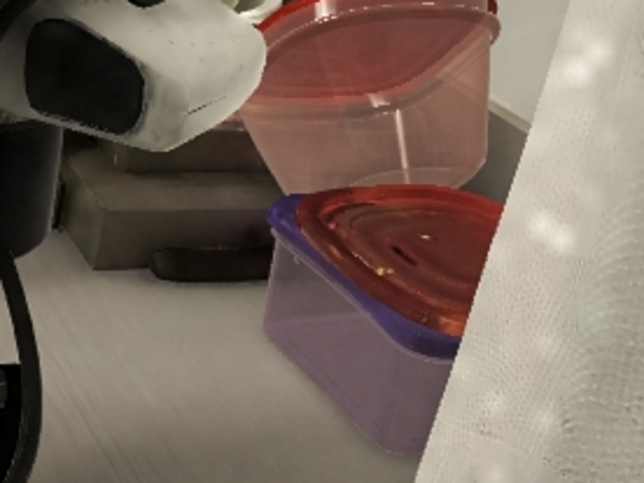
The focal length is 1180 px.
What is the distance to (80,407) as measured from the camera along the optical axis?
0.585m

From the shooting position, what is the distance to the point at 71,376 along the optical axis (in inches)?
23.96

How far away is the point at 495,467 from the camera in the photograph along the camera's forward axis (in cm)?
50.4

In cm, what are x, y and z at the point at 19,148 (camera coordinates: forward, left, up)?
(31.3, 8.1, 2.5)

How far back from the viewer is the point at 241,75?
308 millimetres

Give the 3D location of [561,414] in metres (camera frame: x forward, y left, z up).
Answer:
(0.472, -0.093, -0.068)

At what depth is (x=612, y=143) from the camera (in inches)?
17.16

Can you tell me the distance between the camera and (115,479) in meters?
0.538

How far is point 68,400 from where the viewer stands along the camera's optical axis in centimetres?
58.8

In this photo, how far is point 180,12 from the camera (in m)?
0.306
